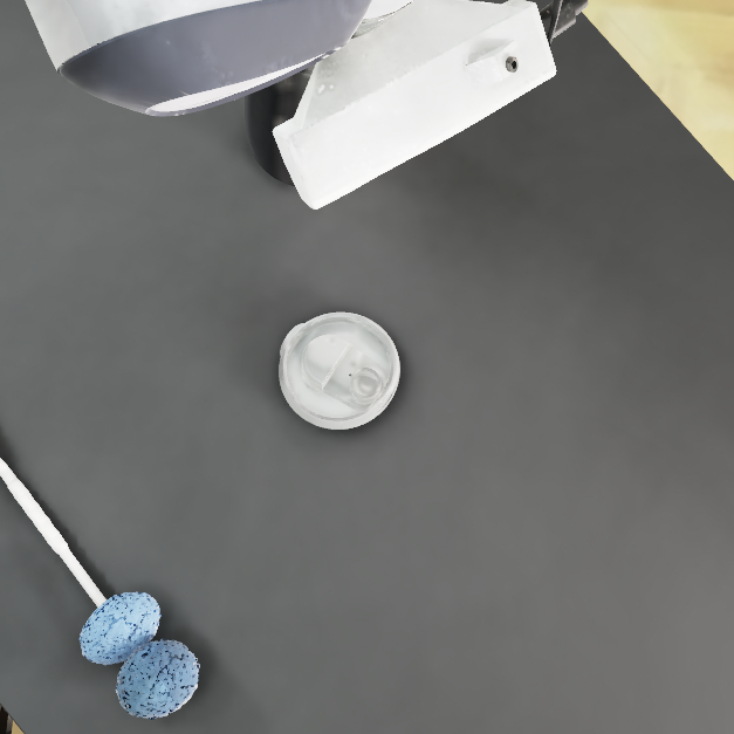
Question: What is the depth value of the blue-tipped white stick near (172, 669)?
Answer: Looks like 31.5 inches.

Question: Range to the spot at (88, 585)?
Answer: Roughly 33.0 inches from the viewpoint.

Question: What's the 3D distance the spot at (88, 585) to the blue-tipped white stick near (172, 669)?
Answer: The distance is about 3.5 inches.

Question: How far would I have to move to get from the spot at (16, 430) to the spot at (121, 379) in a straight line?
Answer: My estimate is 3.3 inches.

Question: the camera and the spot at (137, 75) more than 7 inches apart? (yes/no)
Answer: yes

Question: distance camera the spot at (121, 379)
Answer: 35.1 inches.

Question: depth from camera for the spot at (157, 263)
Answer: I'd say 35.9 inches.

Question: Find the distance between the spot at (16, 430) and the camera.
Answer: That's 34.6 inches.

